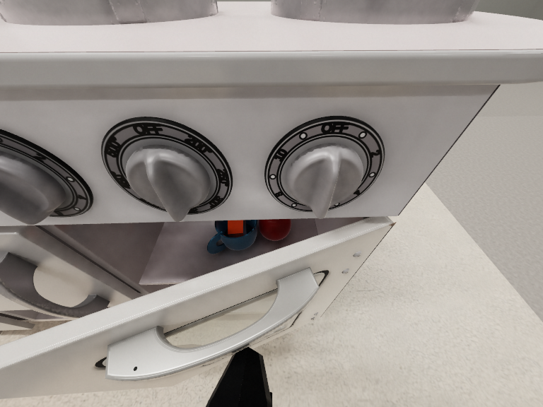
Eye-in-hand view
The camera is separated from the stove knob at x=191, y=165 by 8.7 centimetres.
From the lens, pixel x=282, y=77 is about 6.2 centimetres away.
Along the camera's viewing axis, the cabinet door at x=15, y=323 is 32.1 centimetres out.
